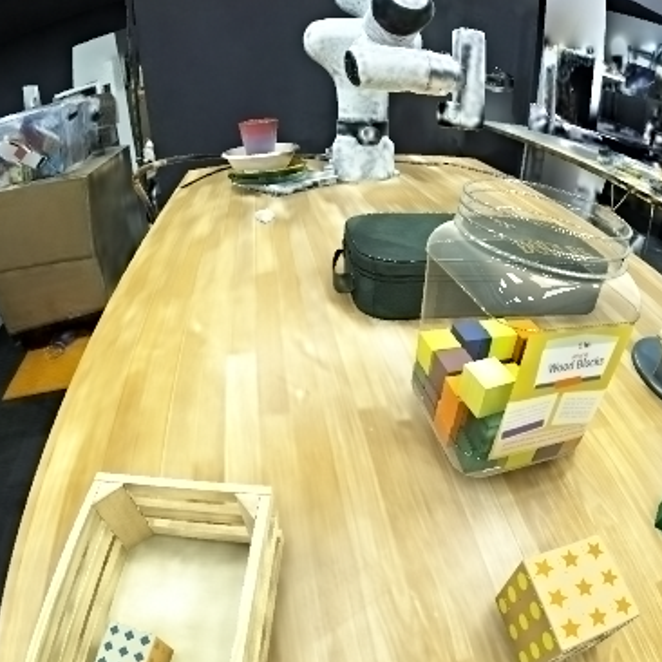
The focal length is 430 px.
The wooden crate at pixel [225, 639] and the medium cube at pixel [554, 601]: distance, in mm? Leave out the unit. 178
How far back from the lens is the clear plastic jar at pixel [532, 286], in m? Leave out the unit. 0.208
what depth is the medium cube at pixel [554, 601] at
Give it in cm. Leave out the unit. 15.7
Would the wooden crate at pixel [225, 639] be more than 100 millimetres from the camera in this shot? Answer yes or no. Yes
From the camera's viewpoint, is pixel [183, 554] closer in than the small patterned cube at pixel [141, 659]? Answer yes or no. No
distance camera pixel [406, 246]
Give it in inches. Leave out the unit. 17.7
